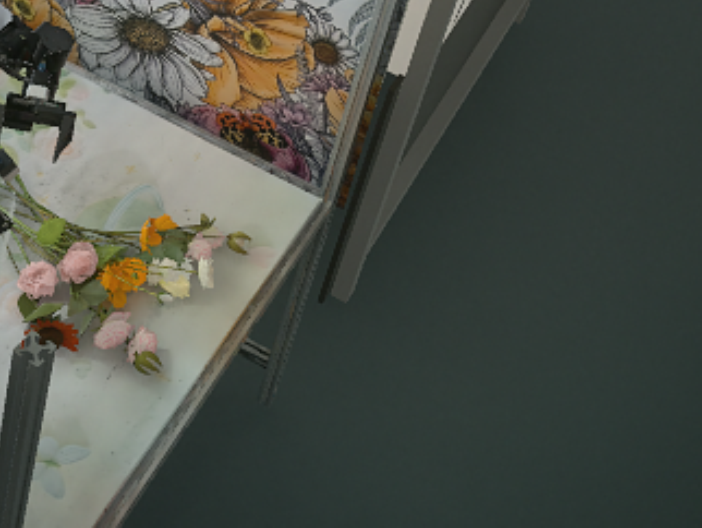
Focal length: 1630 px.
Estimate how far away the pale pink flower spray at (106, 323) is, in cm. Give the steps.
Real size ≈ 21.4 cm
Endpoints: (69, 286), (154, 370)
Apparent size = sqrt((154 - 69)^2 + (370 - 286)^2) = 120 px
Depth = focal length * real size / apparent size = 1630 * 21.4 / 120 = 290.7 cm
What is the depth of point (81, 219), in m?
2.993
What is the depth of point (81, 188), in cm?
304.4
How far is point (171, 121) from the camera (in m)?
3.286
